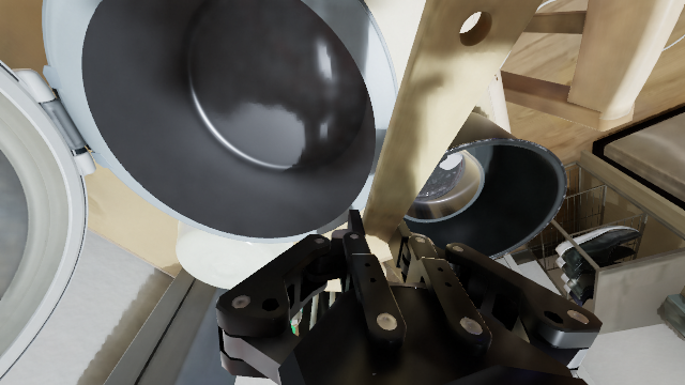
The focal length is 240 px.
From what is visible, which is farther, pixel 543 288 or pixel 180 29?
pixel 180 29

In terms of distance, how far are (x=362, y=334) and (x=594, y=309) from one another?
170.3 cm

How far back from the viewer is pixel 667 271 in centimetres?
96.1

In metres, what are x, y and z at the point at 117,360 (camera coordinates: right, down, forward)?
(-0.502, 0.376, 0.540)

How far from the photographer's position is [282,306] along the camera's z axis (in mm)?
78

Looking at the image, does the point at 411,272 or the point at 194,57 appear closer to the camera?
the point at 411,272

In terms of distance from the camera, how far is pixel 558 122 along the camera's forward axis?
1209 millimetres

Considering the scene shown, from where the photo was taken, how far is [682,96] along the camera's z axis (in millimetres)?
1131

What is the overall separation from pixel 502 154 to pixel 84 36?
0.511 meters

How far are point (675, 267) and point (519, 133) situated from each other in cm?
77.7

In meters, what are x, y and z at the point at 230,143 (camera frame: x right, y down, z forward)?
(-0.162, -0.071, 0.352)

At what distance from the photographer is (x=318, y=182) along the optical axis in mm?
336

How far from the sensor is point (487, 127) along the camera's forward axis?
0.309 m

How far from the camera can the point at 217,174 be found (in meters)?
0.314

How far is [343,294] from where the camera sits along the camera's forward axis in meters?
0.095

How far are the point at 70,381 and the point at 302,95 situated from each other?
706 mm

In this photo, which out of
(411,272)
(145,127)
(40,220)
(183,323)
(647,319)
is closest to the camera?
(411,272)
